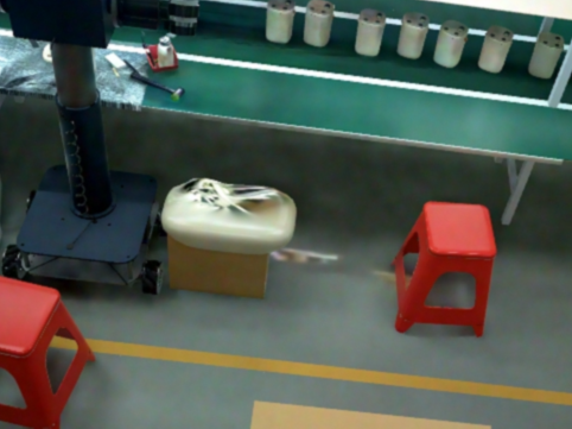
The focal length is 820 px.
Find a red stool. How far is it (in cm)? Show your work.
Position in the image: (464, 233)
Edge pixels: (440, 324), (446, 202)
Span in pixels = sqrt((446 - 440)^2 + (324 - 202)^2) = 122 px
Real span ≈ 51.5 cm
Depth = focal length * real span / span in pixels = 820 * 51.5 / 122 = 346.1 cm
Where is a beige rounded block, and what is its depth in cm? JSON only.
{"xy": [312, 26], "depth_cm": 347.1}
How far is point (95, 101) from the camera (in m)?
2.970
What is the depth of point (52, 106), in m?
4.148
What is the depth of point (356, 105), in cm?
328.8
